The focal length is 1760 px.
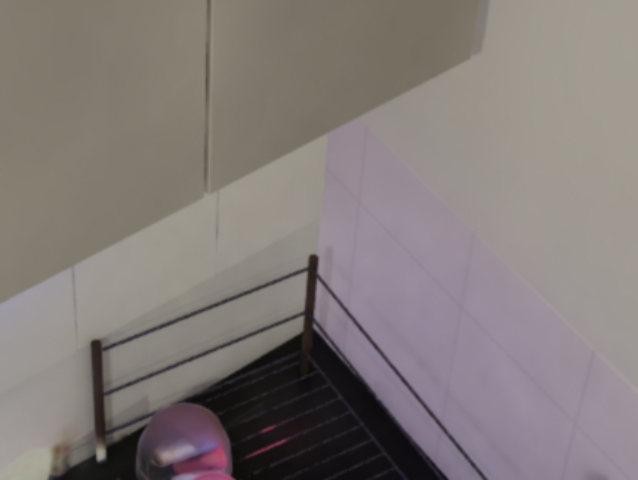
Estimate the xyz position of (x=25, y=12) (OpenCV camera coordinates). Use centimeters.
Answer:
(-21.2, -16.5, 127.6)

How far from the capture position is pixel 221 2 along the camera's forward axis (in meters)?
1.42

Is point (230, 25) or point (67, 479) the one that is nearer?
point (230, 25)

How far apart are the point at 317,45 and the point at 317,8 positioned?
4.2 centimetres

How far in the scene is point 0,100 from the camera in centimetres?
131.1

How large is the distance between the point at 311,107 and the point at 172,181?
0.514 ft

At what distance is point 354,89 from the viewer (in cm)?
161.3

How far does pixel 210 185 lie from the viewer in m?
1.55

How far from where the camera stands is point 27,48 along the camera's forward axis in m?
1.30

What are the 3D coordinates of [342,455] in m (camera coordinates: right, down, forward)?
(0.029, 0.267, 2.174)

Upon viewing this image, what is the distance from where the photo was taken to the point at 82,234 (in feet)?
4.82

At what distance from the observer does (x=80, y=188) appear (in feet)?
4.70

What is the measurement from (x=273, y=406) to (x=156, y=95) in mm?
864

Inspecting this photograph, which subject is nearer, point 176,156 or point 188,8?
point 188,8

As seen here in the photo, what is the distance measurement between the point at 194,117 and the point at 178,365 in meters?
0.68

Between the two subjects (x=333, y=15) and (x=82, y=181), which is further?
(x=333, y=15)

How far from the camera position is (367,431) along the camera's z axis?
2136 mm
